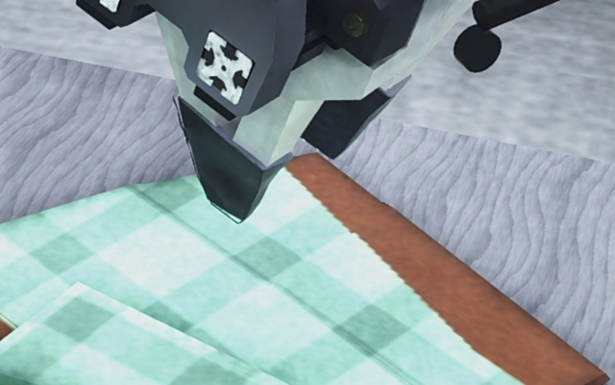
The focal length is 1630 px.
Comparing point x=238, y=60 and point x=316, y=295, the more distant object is point x=316, y=295.
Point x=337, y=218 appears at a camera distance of 46.7 cm.
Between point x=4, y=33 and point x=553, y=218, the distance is 167.4 cm.
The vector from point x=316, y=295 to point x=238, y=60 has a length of 16.5 cm.
